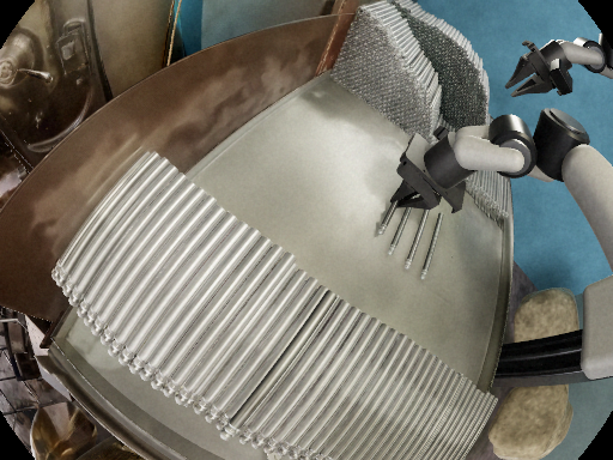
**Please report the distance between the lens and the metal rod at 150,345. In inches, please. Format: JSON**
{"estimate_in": 5}

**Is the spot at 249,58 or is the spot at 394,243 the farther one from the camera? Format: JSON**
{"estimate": "spot at 394,243"}

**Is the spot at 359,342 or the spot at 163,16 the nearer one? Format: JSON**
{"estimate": "spot at 359,342"}

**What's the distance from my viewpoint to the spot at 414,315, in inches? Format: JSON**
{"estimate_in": 12}

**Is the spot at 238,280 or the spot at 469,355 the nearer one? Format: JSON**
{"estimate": "spot at 238,280"}

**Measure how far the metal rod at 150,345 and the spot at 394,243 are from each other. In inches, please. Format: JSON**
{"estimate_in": 13}

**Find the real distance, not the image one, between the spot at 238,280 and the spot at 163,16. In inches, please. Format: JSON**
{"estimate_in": 26}

